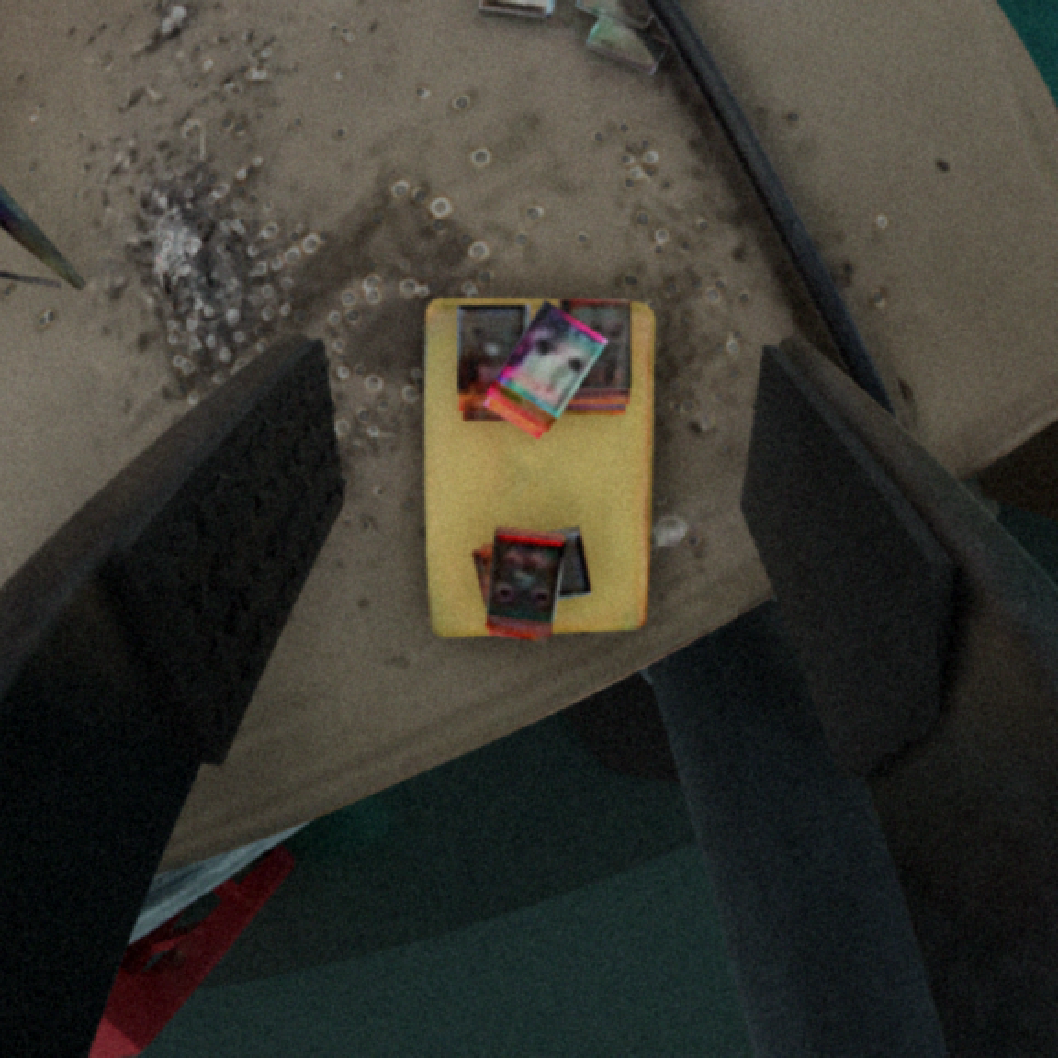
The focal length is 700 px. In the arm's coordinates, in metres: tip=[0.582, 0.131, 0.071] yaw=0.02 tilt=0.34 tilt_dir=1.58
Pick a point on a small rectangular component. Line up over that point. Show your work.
Small rectangular component: pixel (522, 612)
Where the gripper would land: (544, 412)
Gap right in the picture ≈ -0.004 m
Gap up in the picture ≈ -0.034 m
Picture right, in the arm's axes = (cos(yaw), sin(yaw)) = (cos(0.02), sin(0.02)) = (1.000, 0.020)
Picture up, in the arm's axes = (-sin(yaw), cos(yaw)) = (-0.020, 1.000)
Move = gap right × picture right + gap up × picture up = -0.004 × (1.000, 0.020) + (-0.034) × (-0.020, 1.000) = (-0.003, -0.034) m
Target = tip + move = (0.582, 0.131) + (-0.003, -0.034) = (0.579, 0.097) m
Distance to move = √((-0.003)² + (-0.034)²) = 0.034 m
Lined up already (within 0.02 m)? 0.034 ≥ 0.02, so no
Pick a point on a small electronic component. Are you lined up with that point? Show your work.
Small electronic component: pixel (564, 349)
Where the gripper would land: (544, 412)
Gap right in the picture ≈ 0.003 m
Gap up in the picture ≈ 0.010 m
Picture right, in the arm's axes = (cos(yaw), sin(yaw)) = (cos(0.02), sin(0.02)) = (1.000, 0.020)
Picture up, in the arm's axes = (-sin(yaw), cos(yaw)) = (-0.020, 1.000)
Move = gap right × picture right + gap up × picture up = 0.003 × (1.000, 0.020) + 0.010 × (-0.020, 1.000) = (0.003, 0.010) m
Target = tip + move = (0.582, 0.131) + (0.003, 0.010) = (0.585, 0.141) m
Distance to move = √(0.003² + 0.010²) = 0.010 m
Lined up (within 0.02 m)? 0.010 < 0.02, so yes
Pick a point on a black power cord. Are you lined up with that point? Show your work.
Black power cord: pixel (741, 133)
Where the gripper would land: (544, 412)
Gap right in the picture ≈ 0.034 m
Gap up in the picture ≈ 0.050 m
Picture right, in the arm's axes = (cos(yaw), sin(yaw)) = (cos(0.02), sin(0.02)) = (1.000, 0.020)
Picture up, in the arm's axes = (-sin(yaw), cos(yaw)) = (-0.020, 1.000)
Move = gap right × picture right + gap up × picture up = 0.034 × (1.000, 0.020) + 0.050 × (-0.020, 1.000) = (0.033, 0.051) m
Target = tip + move = (0.582, 0.131) + (0.033, 0.051) = (0.615, 0.182) m
Distance to move = √(0.033² + 0.051²) = 0.061 m
Lined up (within 0.02 m)? 0.061 ≥ 0.02, so no
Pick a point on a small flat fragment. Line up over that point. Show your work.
Small flat fragment: pixel (621, 43)
Where the gripper would land: (544, 412)
Gap right in the picture ≈ 0.013 m
Gap up in the picture ≈ 0.070 m
Picture right, in the arm's axes = (cos(yaw), sin(yaw)) = (cos(0.02), sin(0.02)) = (1.000, 0.020)
Picture up, in the arm's axes = (-sin(yaw), cos(yaw)) = (-0.020, 1.000)
Move = gap right × picture right + gap up × picture up = 0.013 × (1.000, 0.020) + 0.070 × (-0.020, 1.000) = (0.012, 0.070) m
Target = tip + move = (0.582, 0.131) + (0.012, 0.070) = (0.594, 0.201) m
Distance to move = √(0.012² + 0.070²) = 0.071 m
Lined up already (within 0.02 m)? 0.071 ≥ 0.02, so no
